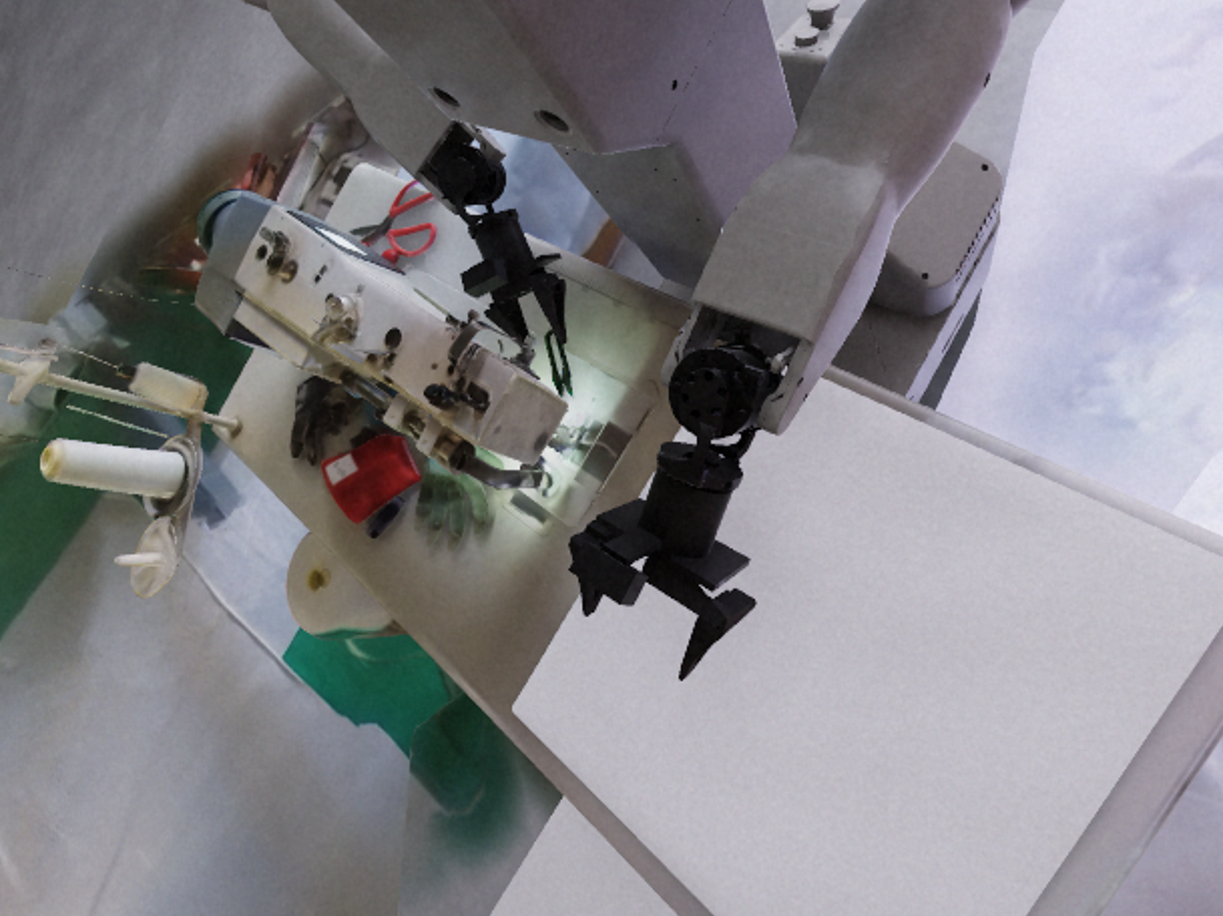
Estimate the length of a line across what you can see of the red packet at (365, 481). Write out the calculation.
Real span ≈ 12.9 cm
Edges: (331, 496), (414, 460)
Apparent span = √((414 − 331)² + (496 − 460)²) = 90 px
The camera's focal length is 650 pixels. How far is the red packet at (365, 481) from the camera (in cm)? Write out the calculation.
Distance = focal length × real span / apparent span = 650 × 12.9 / 90 = 93.2 cm
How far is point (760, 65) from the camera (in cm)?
60.1
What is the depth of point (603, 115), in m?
0.47
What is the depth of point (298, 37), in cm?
75.5
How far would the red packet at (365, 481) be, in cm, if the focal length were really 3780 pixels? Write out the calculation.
Distance = focal length × real span / apparent span = 3780 × 12.9 / 90 = 541.8 cm
